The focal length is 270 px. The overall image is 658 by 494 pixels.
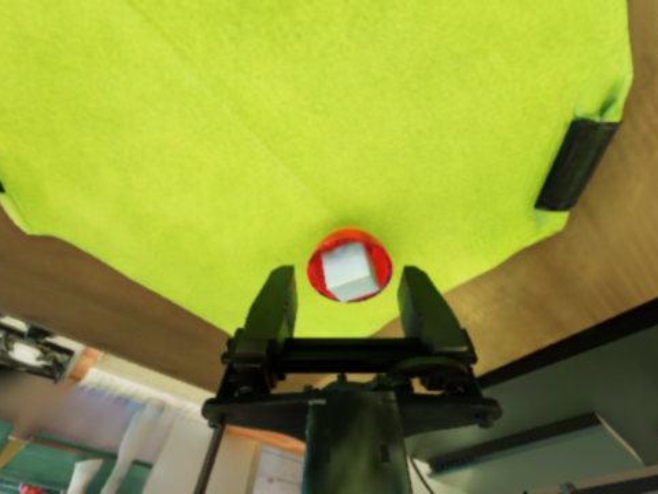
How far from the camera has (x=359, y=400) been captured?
0.280 ft

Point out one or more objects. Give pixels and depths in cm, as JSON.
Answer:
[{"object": "pale cube", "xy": [344, 266], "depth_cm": 14.4}]

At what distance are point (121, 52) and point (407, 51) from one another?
12.3cm

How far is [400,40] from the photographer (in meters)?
0.113

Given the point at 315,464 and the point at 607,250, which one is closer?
the point at 315,464

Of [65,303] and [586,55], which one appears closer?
[586,55]

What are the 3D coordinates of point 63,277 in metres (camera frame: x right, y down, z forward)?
(-0.188, 0.022, 0.203)

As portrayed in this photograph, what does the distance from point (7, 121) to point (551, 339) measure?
38.3cm

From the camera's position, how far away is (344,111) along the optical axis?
0.426ft

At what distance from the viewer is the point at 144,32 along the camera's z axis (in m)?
0.116

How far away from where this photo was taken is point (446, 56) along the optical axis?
115 millimetres

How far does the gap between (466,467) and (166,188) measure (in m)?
0.742

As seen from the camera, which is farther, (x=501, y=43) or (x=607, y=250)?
(x=607, y=250)

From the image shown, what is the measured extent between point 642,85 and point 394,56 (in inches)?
4.54

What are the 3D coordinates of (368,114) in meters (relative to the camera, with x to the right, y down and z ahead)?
(0.019, -0.063, 0.130)

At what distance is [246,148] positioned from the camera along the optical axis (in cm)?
14.2

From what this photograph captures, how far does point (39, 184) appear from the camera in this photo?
158 mm

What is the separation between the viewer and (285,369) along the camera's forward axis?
0.108 m
